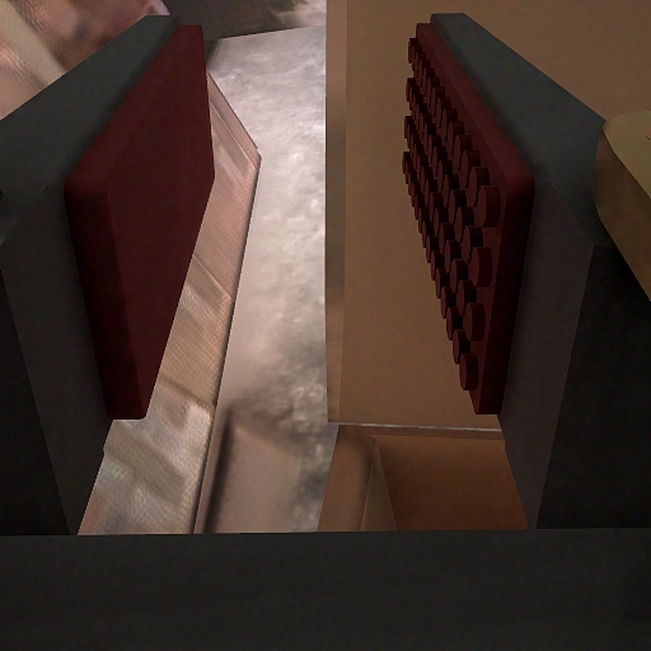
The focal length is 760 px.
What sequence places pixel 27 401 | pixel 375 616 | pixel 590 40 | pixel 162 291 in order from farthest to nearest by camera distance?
pixel 590 40 → pixel 162 291 → pixel 27 401 → pixel 375 616

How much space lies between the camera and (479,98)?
70 millimetres

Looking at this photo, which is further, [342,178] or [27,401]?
[342,178]

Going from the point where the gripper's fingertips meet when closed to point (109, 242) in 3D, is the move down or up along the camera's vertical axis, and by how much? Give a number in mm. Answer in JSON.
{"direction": "down", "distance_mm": 24}

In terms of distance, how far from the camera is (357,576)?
2.4 centimetres

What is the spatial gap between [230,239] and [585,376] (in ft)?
0.86

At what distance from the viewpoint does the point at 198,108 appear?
96 millimetres

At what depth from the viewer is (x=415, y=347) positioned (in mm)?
151

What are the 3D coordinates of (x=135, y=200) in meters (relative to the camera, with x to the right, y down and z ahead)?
(-0.015, -0.010, 0.062)

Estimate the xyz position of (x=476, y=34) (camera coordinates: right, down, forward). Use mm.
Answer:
(18, -34, 89)

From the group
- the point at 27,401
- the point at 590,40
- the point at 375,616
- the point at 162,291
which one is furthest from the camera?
the point at 590,40

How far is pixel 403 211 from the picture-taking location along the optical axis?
0.15 metres

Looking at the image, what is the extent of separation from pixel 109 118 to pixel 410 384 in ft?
0.32

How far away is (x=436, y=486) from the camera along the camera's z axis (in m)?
0.16

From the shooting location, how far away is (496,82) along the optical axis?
0.235 feet

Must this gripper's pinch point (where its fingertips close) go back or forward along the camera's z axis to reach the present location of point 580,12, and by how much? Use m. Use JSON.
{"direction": "forward", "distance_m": 0.039}

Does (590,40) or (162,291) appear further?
(590,40)

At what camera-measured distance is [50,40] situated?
227 mm

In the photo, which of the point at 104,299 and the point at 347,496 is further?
the point at 347,496

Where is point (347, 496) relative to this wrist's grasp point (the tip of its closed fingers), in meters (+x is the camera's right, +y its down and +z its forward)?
(0.007, 0.062, 0.040)

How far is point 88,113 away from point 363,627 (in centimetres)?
5.3

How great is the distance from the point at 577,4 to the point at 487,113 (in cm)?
9.4

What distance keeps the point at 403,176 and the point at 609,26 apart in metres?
0.05

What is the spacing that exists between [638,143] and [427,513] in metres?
0.14

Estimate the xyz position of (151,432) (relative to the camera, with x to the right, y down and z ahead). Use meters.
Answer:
(-0.051, 0.032, 0.225)

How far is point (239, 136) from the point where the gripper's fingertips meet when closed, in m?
0.23

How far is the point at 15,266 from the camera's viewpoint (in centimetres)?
4.5
